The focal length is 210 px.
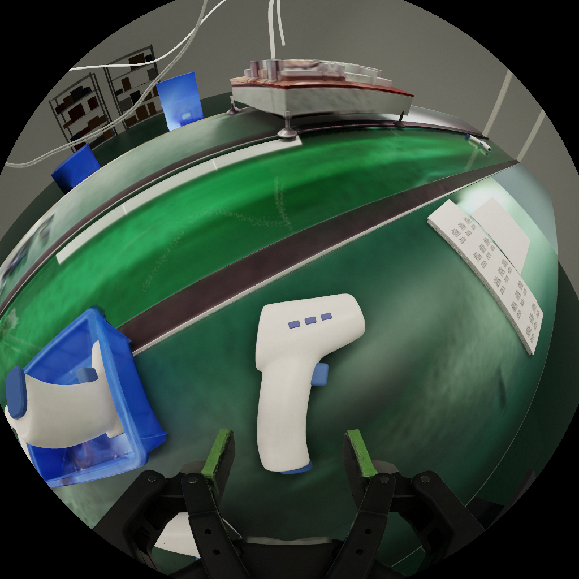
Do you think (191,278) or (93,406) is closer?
(93,406)

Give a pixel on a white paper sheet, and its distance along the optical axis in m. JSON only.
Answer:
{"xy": [518, 240], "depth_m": 0.266}

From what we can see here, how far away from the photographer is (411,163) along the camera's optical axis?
413 mm

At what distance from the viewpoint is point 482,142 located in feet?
2.197

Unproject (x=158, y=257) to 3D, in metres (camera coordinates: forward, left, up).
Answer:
(0.268, 0.189, 0.046)

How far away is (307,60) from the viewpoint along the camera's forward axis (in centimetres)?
33.9

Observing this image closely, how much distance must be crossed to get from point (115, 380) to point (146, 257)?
0.705 feet

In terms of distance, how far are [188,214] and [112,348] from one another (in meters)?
0.246

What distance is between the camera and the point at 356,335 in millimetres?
162

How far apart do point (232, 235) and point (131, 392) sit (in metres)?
0.228

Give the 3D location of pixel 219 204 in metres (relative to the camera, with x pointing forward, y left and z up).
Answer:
(0.316, 0.114, 0.138)

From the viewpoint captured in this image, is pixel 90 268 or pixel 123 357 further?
pixel 90 268

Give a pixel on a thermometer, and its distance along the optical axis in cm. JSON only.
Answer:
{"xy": [292, 323], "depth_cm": 15.7}

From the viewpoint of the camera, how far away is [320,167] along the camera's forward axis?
0.369 m

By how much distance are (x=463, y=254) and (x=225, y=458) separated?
0.342 meters

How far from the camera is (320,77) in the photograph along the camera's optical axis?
362mm

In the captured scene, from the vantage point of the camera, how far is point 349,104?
0.411m

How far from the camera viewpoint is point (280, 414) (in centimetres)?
13.3

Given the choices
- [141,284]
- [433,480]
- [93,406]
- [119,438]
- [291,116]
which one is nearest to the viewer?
[433,480]
